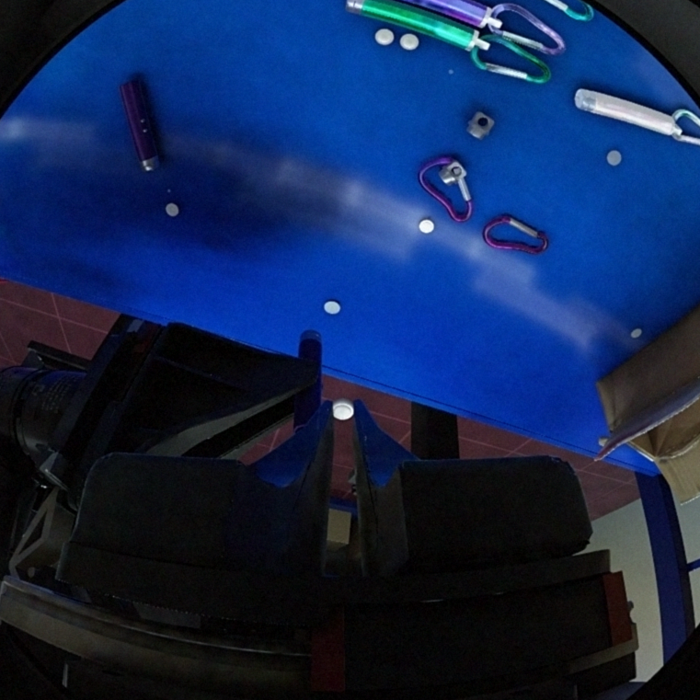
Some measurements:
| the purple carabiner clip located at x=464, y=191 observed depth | 20 centimetres |
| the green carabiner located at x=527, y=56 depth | 14 centimetres |
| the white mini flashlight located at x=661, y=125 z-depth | 13 centimetres |
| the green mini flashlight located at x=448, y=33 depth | 13 centimetres |
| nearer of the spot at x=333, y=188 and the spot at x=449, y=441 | the spot at x=333, y=188 |
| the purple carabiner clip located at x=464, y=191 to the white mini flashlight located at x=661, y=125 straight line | 13 centimetres |
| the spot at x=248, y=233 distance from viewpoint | 25 centimetres |
